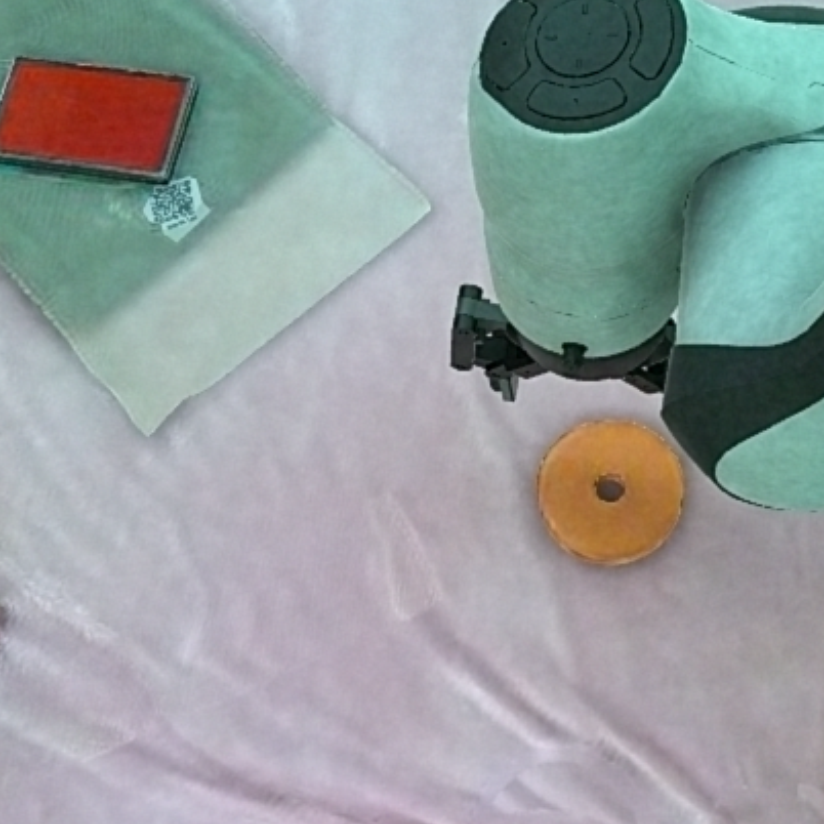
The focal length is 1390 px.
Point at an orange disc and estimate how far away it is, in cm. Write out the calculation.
Location: (620, 521)
Opposite edges: (537, 492), (682, 492)
Apparent size = 682 - 537 = 145 px
Physical size ≈ 8.7 cm
Distance = focal length * physical size / apparent size = 1390 * 8.7 / 145 = 83.4 cm
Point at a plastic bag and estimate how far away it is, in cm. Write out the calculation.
Location: (277, 234)
Opposite edges: (0, 266), (262, 38)
Apparent size = sqrt((262 - 0)^2 + (266 - 38)^2) = 347 px
Physical size ≈ 23.4 cm
Distance = focal length * physical size / apparent size = 1390 * 23.4 / 347 = 93.7 cm
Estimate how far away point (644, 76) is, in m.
0.45
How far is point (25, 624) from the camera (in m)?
0.84
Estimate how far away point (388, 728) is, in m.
0.81
